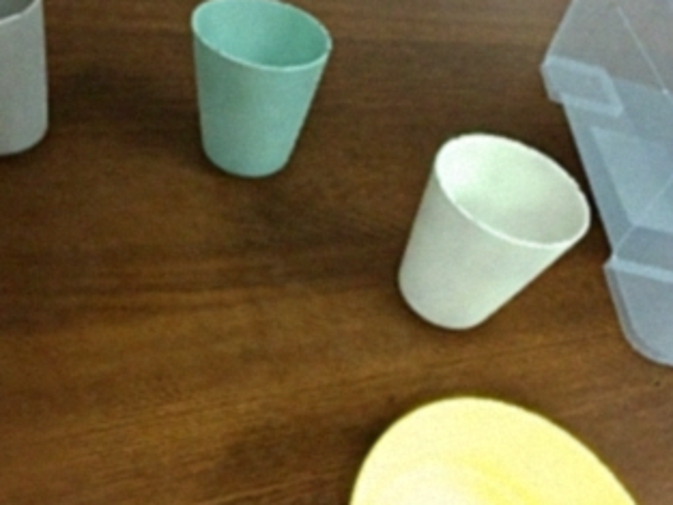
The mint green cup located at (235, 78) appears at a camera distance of 28.1 centimetres.
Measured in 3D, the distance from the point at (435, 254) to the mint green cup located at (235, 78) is 13.7 centimetres.
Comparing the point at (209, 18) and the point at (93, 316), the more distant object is the point at (209, 18).
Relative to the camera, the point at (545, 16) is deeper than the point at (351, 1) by 9.5 centimetres.
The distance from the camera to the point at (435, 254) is 26.4 centimetres.
